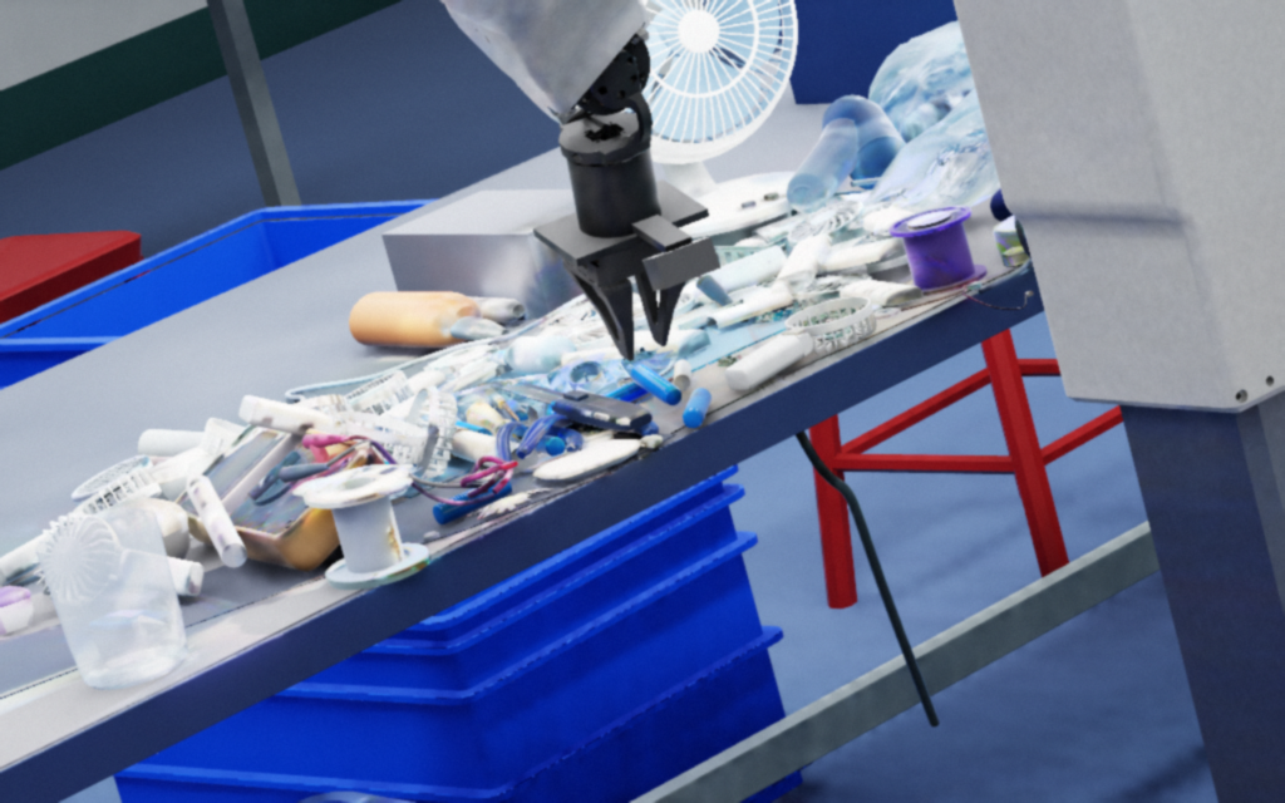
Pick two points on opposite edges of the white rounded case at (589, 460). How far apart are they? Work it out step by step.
Actual size ≈ 7.5 cm
Edges: (539, 479), (640, 441)
Size in pixels = √((640 − 539)² + (479 − 441)²) = 108 px
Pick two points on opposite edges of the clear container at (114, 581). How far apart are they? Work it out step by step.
Actual size ≈ 7.4 cm
Edges: (59, 619), (172, 581)
Size in pixels = √((172 − 59)² + (619 − 581)²) = 119 px
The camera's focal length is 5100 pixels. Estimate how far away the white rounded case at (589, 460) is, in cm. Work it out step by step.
Depth = focal length × actual size ÷ size in pixels = 5100 × 7.5 ÷ 108 = 354.2 cm
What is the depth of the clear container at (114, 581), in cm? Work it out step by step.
Depth = focal length × actual size ÷ size in pixels = 5100 × 7.4 ÷ 119 = 317.1 cm
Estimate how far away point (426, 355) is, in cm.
379.0
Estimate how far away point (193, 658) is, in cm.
320.3
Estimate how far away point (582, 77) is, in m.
3.321
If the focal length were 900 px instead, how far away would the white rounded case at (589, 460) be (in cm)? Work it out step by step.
Depth = focal length × actual size ÷ size in pixels = 900 × 7.5 ÷ 108 = 62.5 cm
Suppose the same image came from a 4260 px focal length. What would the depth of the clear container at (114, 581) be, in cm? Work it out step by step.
Depth = focal length × actual size ÷ size in pixels = 4260 × 7.4 ÷ 119 = 264.9 cm
